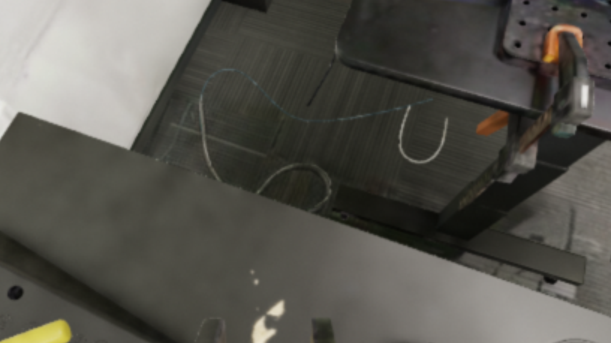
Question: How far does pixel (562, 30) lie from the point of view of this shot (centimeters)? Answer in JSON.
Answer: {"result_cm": 39.5}

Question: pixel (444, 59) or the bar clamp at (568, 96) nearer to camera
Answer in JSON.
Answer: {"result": "bar clamp at (568, 96)"}

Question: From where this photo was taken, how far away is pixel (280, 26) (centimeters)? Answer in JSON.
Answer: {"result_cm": 137.7}

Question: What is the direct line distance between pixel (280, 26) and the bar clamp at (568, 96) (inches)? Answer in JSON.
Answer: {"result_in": 44.9}

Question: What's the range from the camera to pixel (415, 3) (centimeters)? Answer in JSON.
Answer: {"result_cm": 43.4}

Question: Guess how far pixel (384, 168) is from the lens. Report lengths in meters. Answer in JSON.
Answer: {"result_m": 1.186}

